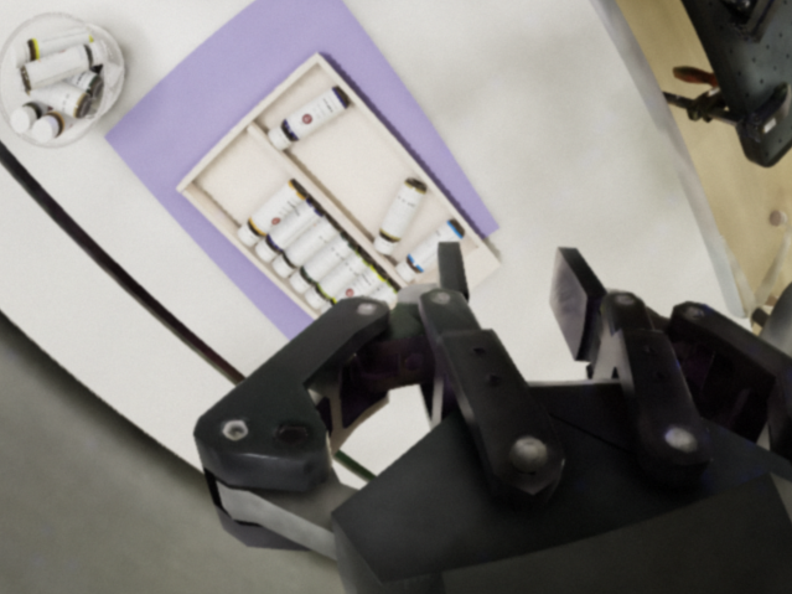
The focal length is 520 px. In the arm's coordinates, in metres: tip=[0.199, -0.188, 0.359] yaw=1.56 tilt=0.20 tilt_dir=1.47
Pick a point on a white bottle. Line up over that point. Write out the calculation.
White bottle: at (65, 65)
Going straight down, the gripper lands at: (376, 111)
Gap right in the picture ≈ -0.273 m
Gap up in the picture ≈ 0.071 m
Picture right, in the arm's axes = (cos(yaw), sin(yaw)) = (cos(1.56), sin(1.56)) = (0.011, 1.000)
Picture up, in the arm's axes = (-sin(yaw), cos(yaw)) = (-1.000, 0.011)
Move = gap right × picture right + gap up × picture up = -0.273 × (0.011, 1.000) + 0.071 × (-1.000, 0.011) = (-0.074, -0.272) m
New position = tip + move = (0.199, -0.188) + (-0.074, -0.272) = (0.125, -0.460) m
Length of the move = √((-0.074)² + (-0.272)²) = 0.282 m
Lined up already (within 0.02 m)? 0.282 ≥ 0.02, so no
